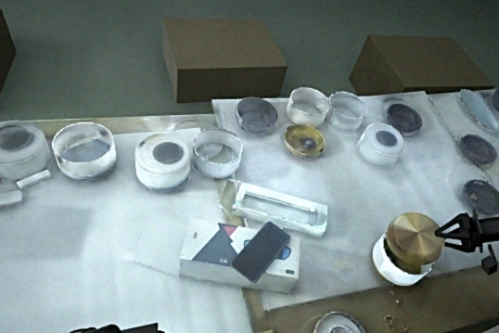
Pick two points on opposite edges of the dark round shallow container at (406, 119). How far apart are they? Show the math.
True span ≈ 14.1 cm
Opposite edges: (386, 110), (419, 126)
Apparent span = √((419 - 386)² + (126 - 110)²) = 37 px
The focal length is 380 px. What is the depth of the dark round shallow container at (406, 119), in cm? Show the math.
Distance from the camera = focal length × true span / apparent span = 380 × 14.1 / 37 = 144.8 cm
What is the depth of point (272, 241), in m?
0.899
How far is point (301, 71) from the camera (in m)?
2.161
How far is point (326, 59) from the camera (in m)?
2.294
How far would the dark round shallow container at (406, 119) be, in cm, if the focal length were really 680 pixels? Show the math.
Distance from the camera = focal length × true span / apparent span = 680 × 14.1 / 37 = 259.1 cm
